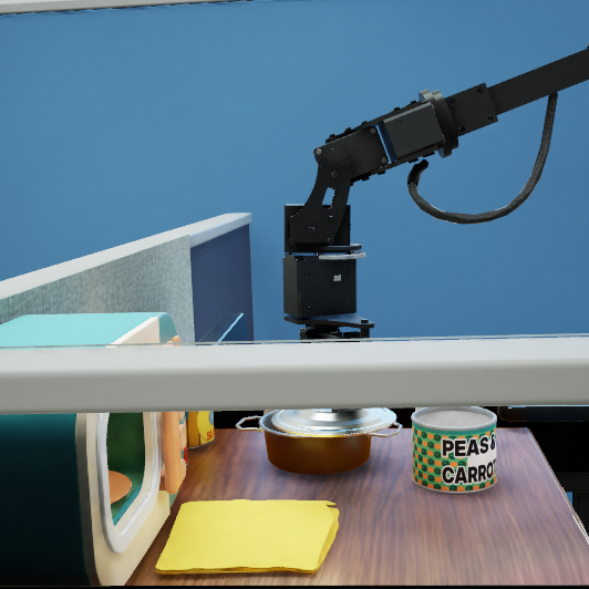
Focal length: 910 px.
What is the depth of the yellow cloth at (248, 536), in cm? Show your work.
Physical size ≈ 11.1 cm
Opposite edges: (168, 536), (335, 536)
Size in pixels = 335 - 168 = 167 px
Distance from the camera = focal length · physical size / size in pixels = 910 · 11.1 / 167 = 60.5 cm
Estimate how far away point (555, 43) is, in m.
1.77
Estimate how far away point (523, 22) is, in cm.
176.9
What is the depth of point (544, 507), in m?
0.65
